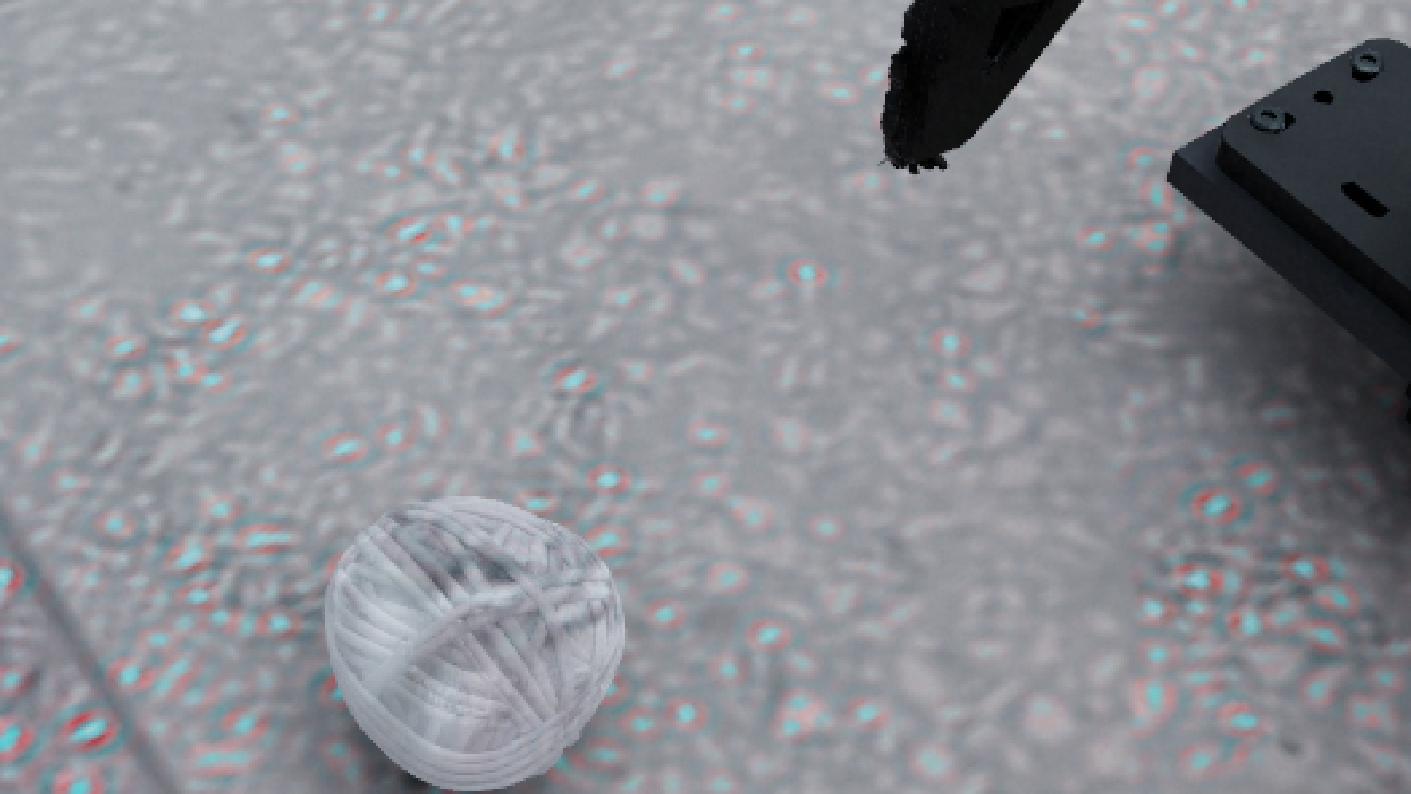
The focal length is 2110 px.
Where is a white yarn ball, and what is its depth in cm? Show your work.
Location: (465, 682)
Edges: (332, 573), (598, 706)
Span in pixels = √((598 − 332)² + (706 − 573)²) = 297 px
Physical span ≈ 7.5 cm
Distance from the camera = focal length × physical span ÷ span in pixels = 2110 × 7.5 ÷ 297 = 53.3 cm
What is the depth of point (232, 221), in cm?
68.5
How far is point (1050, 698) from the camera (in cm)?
56.4
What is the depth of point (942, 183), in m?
0.68
